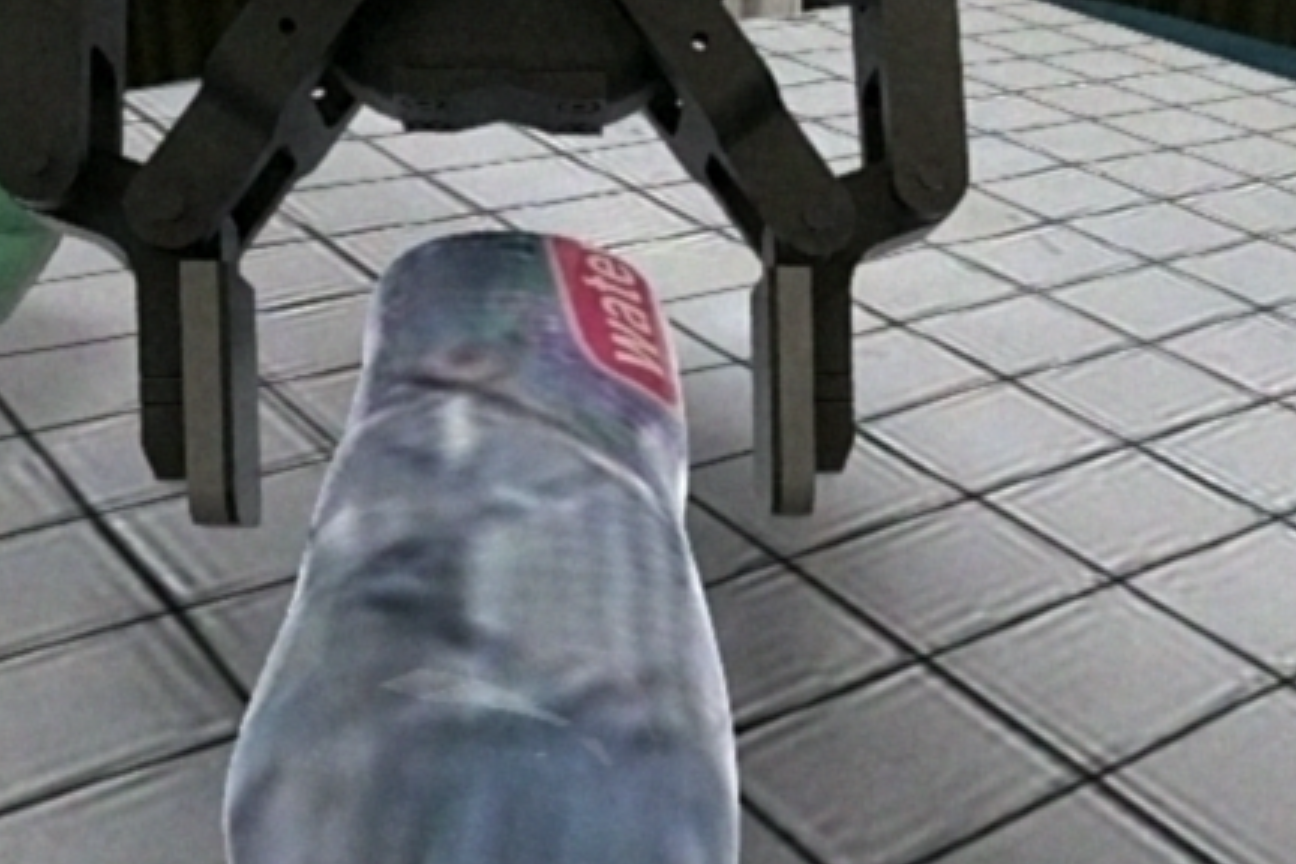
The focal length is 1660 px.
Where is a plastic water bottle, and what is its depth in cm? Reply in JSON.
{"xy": [559, 760], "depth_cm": 16.9}
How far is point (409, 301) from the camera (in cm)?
26.8
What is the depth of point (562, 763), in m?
0.17
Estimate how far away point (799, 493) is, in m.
0.25
